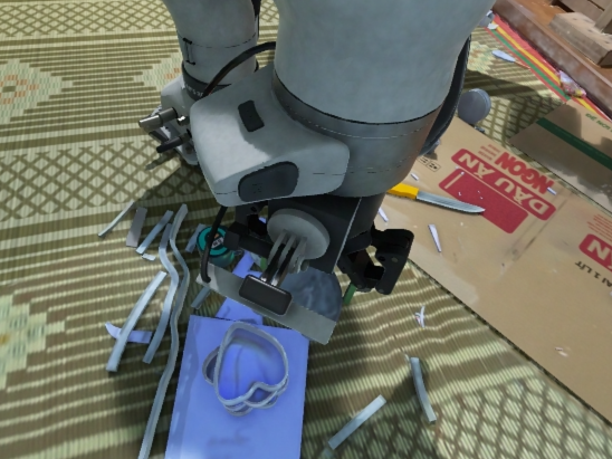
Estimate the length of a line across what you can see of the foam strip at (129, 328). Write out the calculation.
Real span ~ 15.0 cm
Opposite edges: (108, 370), (160, 270)
Apparent span = sqrt((160 - 108)**2 + (370 - 270)**2) = 113 px
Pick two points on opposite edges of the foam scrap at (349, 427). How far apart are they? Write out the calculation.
Real span ~ 9.2 cm
Opposite edges: (329, 446), (383, 397)
Apparent span = sqrt((383 - 329)**2 + (446 - 397)**2) = 73 px
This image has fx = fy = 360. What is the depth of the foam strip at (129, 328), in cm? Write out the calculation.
Depth = focal length * real span / apparent span = 360 * 15.0 / 113 = 47.8 cm
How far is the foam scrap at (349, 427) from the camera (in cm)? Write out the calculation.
Depth = focal length * real span / apparent span = 360 * 9.2 / 73 = 45.4 cm
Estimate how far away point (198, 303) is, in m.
0.502
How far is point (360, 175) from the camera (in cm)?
18.2
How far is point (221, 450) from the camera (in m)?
0.407
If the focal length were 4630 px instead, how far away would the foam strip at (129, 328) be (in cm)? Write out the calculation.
Depth = focal length * real span / apparent span = 4630 * 15.0 / 113 = 614.6 cm
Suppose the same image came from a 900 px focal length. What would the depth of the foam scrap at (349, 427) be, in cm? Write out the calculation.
Depth = focal length * real span / apparent span = 900 * 9.2 / 73 = 113.4 cm
